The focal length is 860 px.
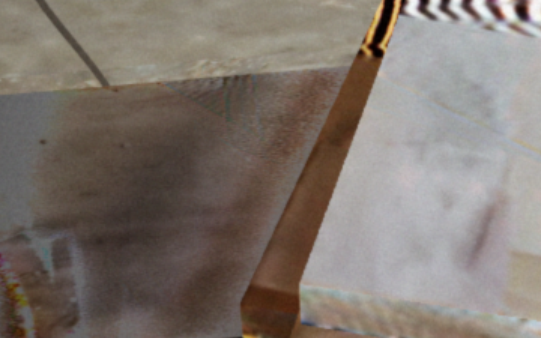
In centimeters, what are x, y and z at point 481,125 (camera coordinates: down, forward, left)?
(-2.3, 45.8, -11.4)

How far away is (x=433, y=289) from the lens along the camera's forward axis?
1.162 ft

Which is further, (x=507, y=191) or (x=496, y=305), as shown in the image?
(x=507, y=191)

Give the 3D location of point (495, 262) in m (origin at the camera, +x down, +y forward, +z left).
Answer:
(0.040, 0.366, -0.097)

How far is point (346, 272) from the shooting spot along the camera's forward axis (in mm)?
365

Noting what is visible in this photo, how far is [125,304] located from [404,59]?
221 millimetres

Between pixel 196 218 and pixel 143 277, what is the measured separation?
0.198 ft

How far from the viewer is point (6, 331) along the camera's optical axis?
0.477m

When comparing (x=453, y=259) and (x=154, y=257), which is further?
(x=154, y=257)

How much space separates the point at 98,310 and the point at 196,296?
54mm

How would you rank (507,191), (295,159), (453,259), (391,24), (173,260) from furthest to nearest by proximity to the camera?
(391,24) → (295,159) → (173,260) → (507,191) → (453,259)

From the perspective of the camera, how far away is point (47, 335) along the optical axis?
47.3cm

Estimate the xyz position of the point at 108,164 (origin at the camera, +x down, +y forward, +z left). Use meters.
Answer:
(-0.003, 0.608, 0.113)

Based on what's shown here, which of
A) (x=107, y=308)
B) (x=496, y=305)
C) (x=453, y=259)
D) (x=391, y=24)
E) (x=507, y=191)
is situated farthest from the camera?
(x=391, y=24)

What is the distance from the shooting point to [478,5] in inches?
23.11

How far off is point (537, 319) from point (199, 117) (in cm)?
36.9

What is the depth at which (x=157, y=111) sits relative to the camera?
665 mm

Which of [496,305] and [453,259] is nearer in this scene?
[496,305]

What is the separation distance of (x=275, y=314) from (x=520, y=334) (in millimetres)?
124

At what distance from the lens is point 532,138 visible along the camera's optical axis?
0.445 meters

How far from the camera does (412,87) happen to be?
1.622 ft

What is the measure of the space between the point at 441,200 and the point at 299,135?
0.236 m

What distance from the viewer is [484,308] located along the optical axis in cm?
34.3
